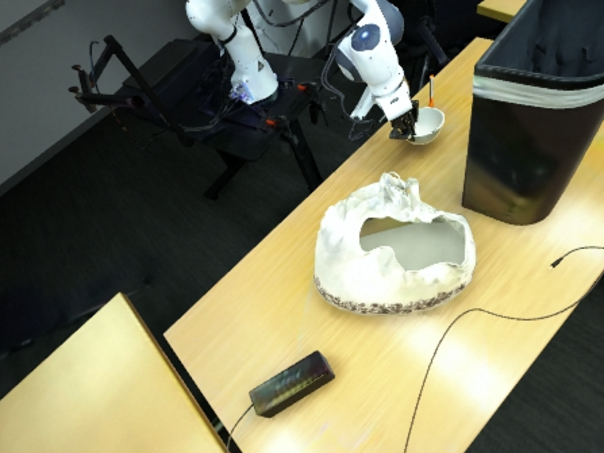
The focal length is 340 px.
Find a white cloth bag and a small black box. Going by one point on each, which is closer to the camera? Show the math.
White cloth bag: at (403, 257), depth ~ 90.9 cm
Small black box: at (288, 394), depth ~ 74.2 cm
Comparison: 74.2 < 90.9
Answer: small black box
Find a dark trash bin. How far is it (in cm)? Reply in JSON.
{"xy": [511, 138], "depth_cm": 66.8}
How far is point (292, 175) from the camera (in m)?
2.248
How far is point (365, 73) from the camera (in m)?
0.780
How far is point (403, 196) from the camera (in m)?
0.797
